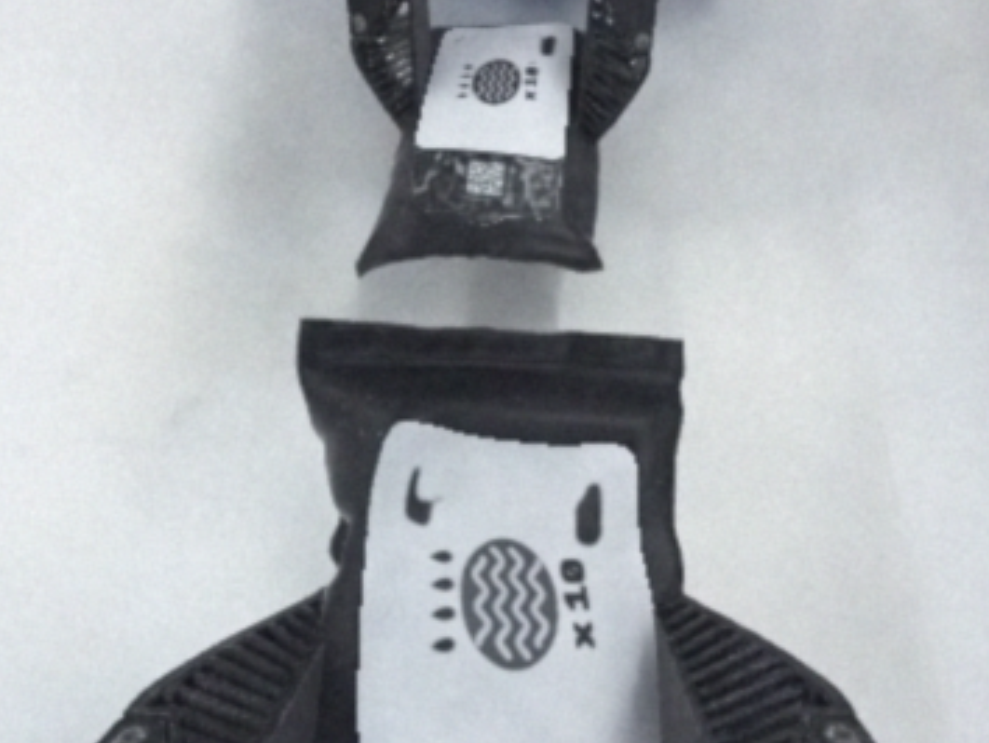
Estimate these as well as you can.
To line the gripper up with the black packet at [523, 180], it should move 0.3 centimetres right and 10.9 centimetres up.
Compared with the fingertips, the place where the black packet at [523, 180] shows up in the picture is higher.
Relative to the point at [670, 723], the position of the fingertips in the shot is higher.
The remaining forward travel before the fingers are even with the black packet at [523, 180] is 9.6 centimetres.
